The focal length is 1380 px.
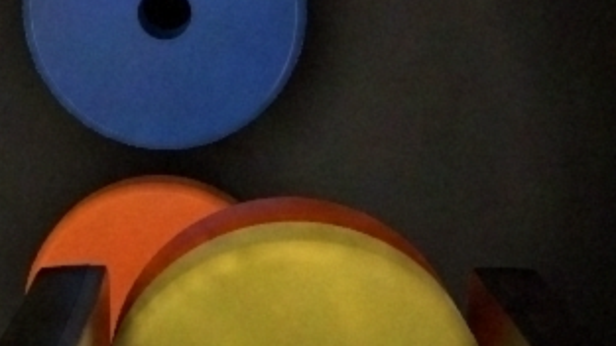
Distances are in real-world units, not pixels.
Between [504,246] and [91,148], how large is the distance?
0.061 metres

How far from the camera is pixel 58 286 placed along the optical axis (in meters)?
0.133

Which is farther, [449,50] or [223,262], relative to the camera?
[449,50]

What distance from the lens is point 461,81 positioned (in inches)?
7.78

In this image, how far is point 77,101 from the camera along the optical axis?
183 millimetres

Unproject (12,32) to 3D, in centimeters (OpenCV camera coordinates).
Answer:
(-4.2, -2.0, 19.3)

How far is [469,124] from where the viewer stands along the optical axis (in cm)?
19.9

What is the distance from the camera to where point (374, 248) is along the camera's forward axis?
0.417 feet

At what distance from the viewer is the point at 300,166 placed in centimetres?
19.9

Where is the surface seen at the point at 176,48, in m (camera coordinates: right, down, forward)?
(-0.018, -0.017, 0.182)

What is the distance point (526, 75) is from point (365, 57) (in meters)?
0.023

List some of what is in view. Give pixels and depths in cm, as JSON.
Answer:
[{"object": "blue disc", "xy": [254, 10], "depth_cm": 18.2}]

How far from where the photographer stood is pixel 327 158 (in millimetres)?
199

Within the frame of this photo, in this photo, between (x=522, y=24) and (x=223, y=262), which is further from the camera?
(x=522, y=24)

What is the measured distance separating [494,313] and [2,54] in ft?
0.299

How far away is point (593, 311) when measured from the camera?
0.193 meters
